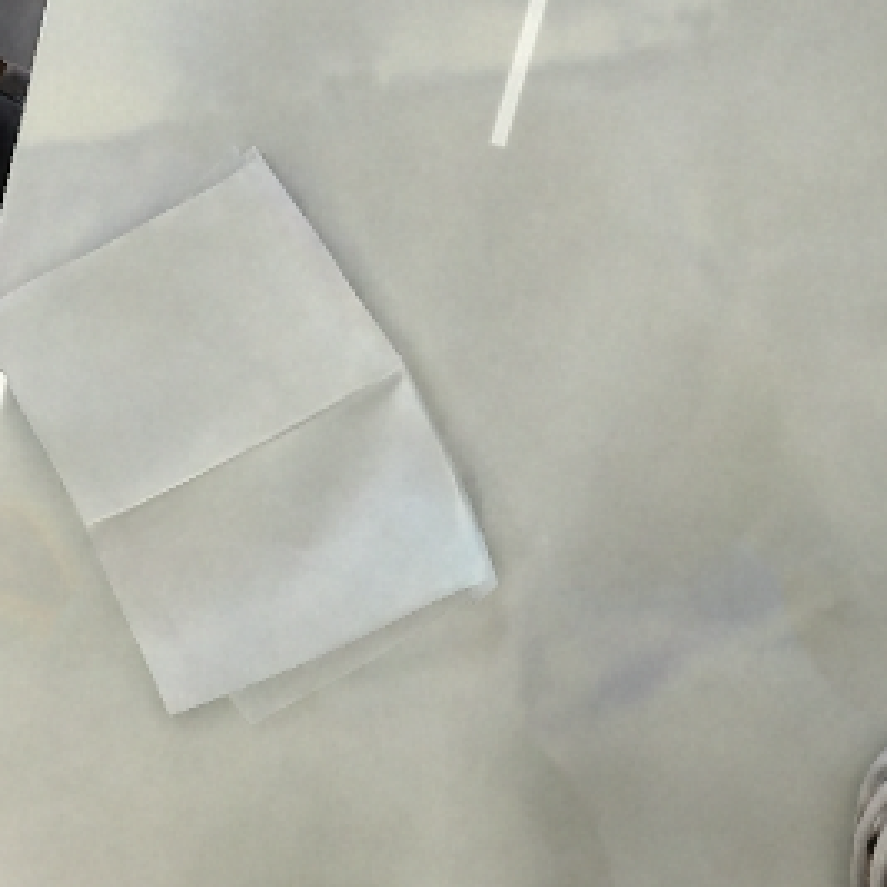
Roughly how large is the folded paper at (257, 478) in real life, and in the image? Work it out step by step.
True size ~ 16.5 cm
Endpoints: (133, 229), (353, 670)
Size in pixels = sqrt((353 - 133)**2 + (670 - 229)**2) = 493 px
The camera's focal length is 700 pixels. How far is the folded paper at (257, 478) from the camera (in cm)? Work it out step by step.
Depth = focal length * true size / size in pixels = 700 * 16.5 / 493 = 23.4 cm
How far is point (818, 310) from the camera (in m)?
0.229
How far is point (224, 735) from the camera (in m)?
0.245
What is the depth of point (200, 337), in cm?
22.9
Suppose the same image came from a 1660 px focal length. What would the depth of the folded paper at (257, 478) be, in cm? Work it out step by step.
Depth = focal length * true size / size in pixels = 1660 * 16.5 / 493 = 55.6 cm
